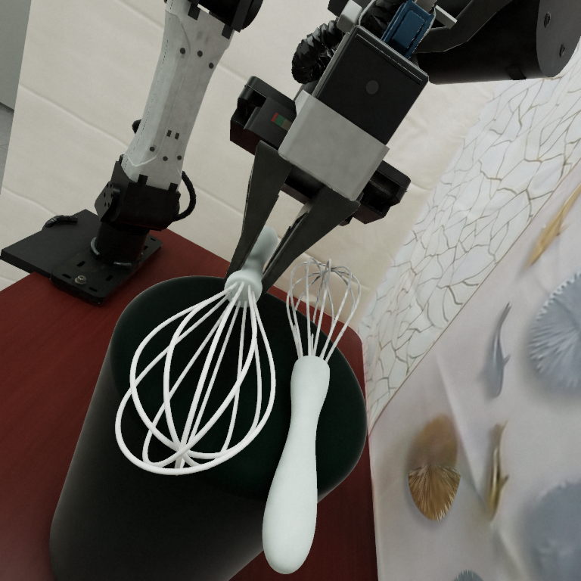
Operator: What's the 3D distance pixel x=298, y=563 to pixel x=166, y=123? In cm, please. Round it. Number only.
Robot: 44
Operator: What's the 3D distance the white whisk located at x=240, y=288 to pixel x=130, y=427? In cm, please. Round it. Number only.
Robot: 8
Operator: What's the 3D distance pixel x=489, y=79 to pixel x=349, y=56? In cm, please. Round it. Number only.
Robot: 11
